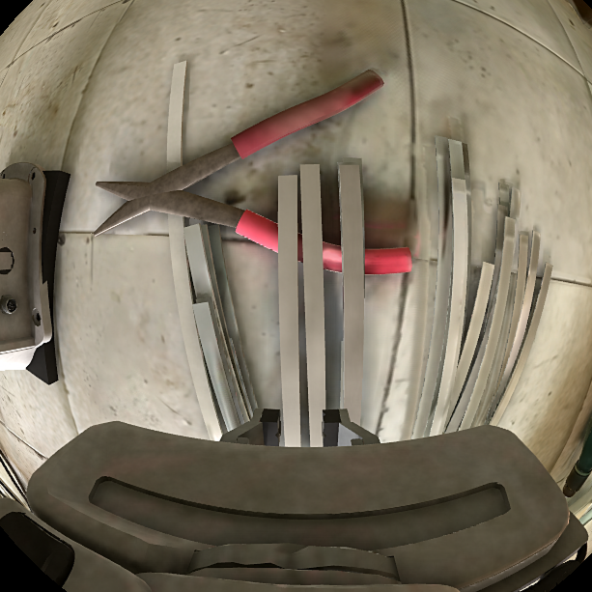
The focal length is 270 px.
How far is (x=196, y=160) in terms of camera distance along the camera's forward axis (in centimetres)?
15.9

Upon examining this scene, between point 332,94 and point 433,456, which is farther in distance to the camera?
point 332,94

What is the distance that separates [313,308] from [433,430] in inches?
5.47

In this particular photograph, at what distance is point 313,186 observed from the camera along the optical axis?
15.1 cm

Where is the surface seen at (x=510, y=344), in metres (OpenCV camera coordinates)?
(0.180, 0.044, 0.177)

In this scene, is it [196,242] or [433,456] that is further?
[196,242]

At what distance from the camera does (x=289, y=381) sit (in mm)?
171

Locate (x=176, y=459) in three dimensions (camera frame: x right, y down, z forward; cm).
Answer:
(-4.7, 6.4, 8.6)

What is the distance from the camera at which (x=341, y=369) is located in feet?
0.599

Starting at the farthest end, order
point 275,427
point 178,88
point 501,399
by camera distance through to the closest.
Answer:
point 501,399, point 178,88, point 275,427

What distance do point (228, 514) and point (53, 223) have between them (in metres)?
0.253

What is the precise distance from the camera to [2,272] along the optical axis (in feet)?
0.437

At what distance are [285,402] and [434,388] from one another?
114 mm

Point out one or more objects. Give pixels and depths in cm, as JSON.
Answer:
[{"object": "grey metal strip", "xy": [290, 331], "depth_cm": 16.6}, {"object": "long thin strip", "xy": [460, 268], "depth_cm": 16.0}, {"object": "red handled tin snips", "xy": [180, 204], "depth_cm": 16.3}]

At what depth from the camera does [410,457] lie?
8.7 centimetres

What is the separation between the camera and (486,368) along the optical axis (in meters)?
0.172

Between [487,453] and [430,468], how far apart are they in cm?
2.7

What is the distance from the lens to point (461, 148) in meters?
0.153
